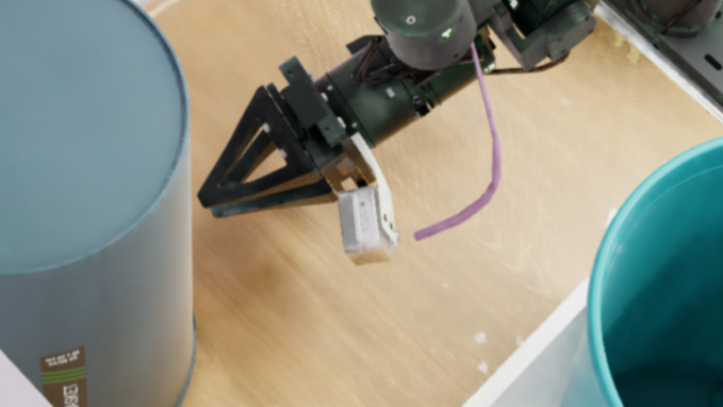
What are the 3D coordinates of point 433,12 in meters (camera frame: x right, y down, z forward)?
(0.043, -0.113, 1.128)

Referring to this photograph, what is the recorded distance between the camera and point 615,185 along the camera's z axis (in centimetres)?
134.4

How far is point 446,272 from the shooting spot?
1296 mm

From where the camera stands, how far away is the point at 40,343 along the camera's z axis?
1009mm

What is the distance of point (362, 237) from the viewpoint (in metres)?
1.170

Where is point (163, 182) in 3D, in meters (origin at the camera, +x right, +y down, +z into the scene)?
(-0.101, -0.011, 0.979)

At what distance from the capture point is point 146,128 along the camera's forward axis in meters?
0.993

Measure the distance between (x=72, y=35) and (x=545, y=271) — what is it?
0.425m

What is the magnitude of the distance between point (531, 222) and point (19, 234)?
0.467 m

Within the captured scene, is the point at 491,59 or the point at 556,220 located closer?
the point at 491,59

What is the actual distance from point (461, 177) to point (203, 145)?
180 mm

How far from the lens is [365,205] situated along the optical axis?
1.175 meters

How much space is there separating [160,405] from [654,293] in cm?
31.0

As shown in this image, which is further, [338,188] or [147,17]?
[338,188]

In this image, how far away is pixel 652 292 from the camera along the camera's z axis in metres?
1.142

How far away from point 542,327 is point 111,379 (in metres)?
0.248

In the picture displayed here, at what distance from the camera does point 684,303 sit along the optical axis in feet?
3.842

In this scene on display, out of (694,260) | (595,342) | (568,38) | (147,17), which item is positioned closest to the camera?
(595,342)

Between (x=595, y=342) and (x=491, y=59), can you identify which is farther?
(x=491, y=59)

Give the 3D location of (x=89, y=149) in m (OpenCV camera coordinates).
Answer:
(-0.140, -0.028, 0.983)

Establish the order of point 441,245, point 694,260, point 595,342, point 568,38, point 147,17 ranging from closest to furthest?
point 595,342
point 147,17
point 694,260
point 568,38
point 441,245

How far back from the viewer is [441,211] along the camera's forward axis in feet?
4.324

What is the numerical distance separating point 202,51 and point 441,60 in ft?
0.822
